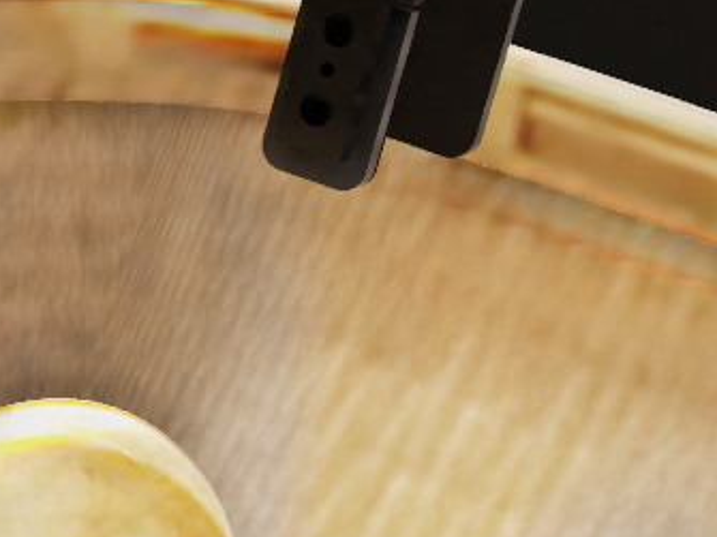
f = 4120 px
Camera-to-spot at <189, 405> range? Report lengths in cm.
Roughly 111.9 centimetres
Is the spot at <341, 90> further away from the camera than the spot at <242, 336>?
No
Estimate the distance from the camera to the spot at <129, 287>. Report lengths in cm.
Roughly 112.3 centimetres
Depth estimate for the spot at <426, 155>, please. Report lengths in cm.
Roughly 112.2 centimetres
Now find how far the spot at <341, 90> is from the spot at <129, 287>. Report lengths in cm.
Roughly 34.5 centimetres
